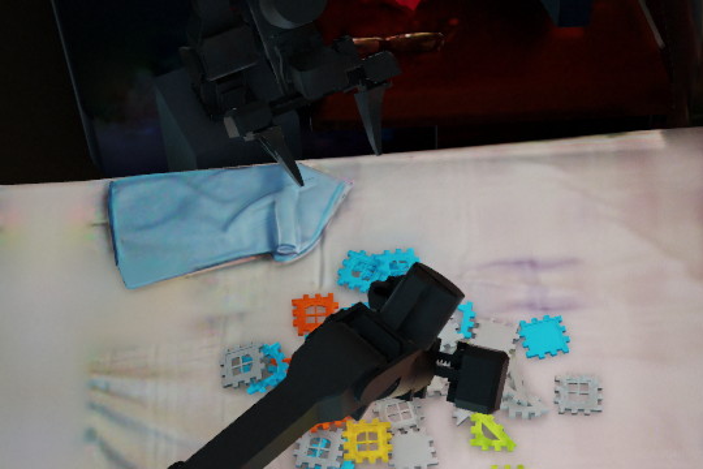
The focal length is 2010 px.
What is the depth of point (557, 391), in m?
2.27
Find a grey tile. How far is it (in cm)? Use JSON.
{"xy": [517, 386], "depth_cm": 225.8}
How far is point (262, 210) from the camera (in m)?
2.41
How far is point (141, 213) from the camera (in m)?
2.42
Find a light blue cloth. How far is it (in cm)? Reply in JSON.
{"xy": [181, 242], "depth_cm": 239.0}
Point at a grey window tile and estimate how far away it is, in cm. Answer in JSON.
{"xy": [413, 409], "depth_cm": 225.7}
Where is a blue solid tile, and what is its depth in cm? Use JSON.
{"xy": [550, 334], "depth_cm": 231.4}
